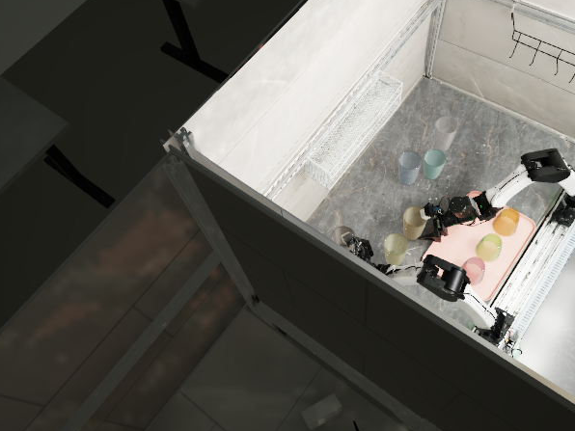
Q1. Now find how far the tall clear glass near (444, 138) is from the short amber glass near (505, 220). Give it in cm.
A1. 39

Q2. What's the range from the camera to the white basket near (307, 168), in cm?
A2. 175

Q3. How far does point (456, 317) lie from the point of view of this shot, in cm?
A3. 181

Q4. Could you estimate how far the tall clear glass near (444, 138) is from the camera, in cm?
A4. 202

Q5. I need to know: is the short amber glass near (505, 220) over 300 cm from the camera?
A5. No.

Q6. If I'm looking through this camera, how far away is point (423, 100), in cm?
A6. 225

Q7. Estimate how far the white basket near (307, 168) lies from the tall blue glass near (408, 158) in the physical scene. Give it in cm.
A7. 49

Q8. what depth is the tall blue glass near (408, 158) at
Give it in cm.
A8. 202

